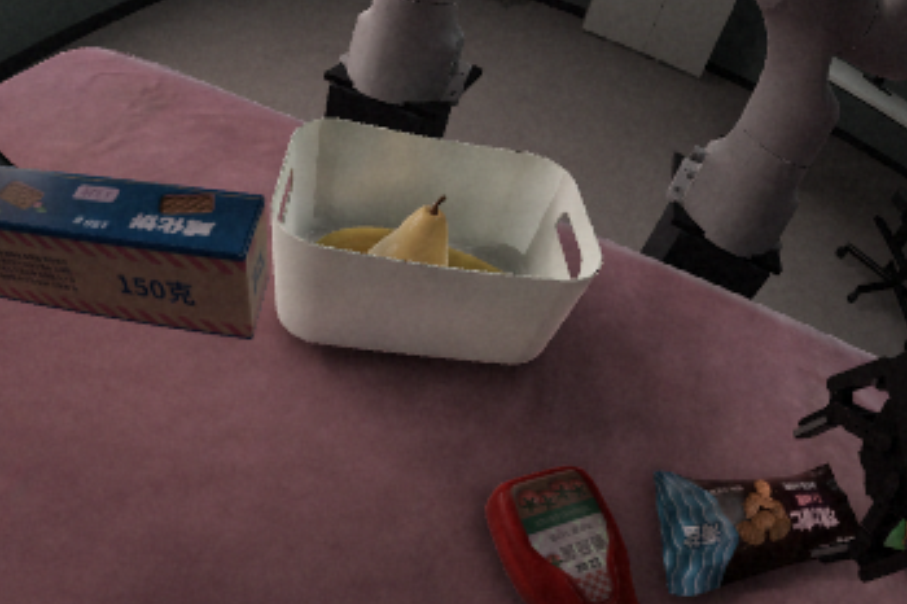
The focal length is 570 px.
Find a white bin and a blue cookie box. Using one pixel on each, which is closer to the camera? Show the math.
White bin: pixel (498, 206), depth ~ 52.4 cm
Blue cookie box: pixel (40, 252), depth ~ 20.7 cm
Comparison: 20.7 < 52.4
Answer: blue cookie box
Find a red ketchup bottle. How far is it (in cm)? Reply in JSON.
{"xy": [553, 571], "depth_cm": 29.6}
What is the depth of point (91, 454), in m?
0.300
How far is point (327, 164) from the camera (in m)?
0.477
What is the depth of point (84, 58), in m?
0.637
